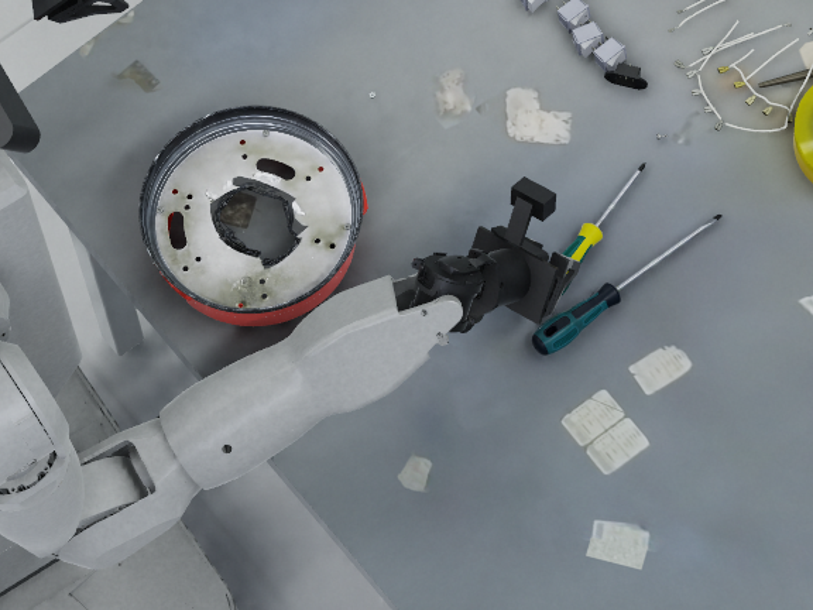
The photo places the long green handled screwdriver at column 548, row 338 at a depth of 14.6 feet.
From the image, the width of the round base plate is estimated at 0.8 feet.
